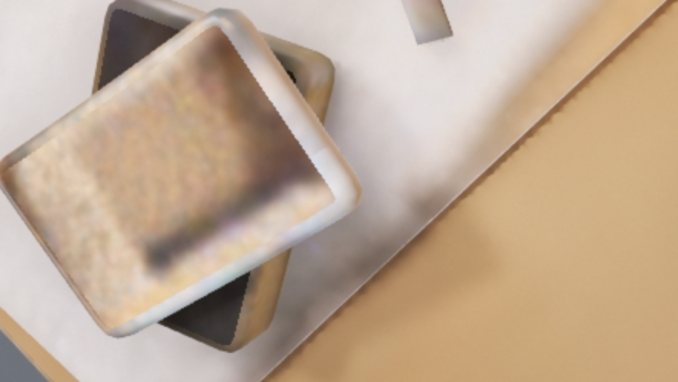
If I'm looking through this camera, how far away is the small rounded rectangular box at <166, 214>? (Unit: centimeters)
Approximately 25.9 centimeters.
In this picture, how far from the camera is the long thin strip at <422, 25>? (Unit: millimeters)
Approximately 255 millimeters.
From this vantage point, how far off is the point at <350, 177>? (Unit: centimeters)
Approximately 24.2 centimeters.
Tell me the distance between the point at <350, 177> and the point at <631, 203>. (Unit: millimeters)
Approximately 66 millimeters.
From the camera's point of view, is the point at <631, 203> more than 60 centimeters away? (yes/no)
No.
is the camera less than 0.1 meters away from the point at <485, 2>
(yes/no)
No.
